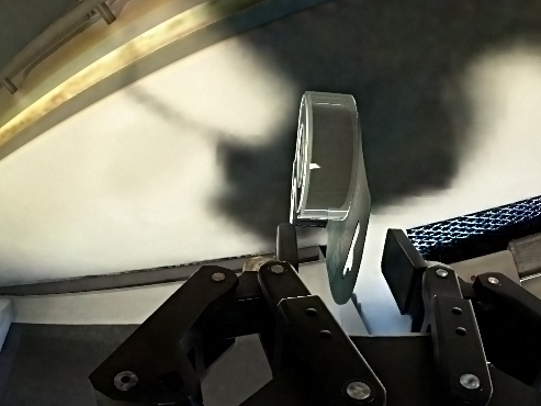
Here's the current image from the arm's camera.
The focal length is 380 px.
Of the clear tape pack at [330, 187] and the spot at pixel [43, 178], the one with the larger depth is the spot at pixel [43, 178].
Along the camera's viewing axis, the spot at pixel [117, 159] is 238 mm out.
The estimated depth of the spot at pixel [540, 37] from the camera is 151 mm.
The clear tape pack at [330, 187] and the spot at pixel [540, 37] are 139 mm apart.
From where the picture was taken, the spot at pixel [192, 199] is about 268 mm away.
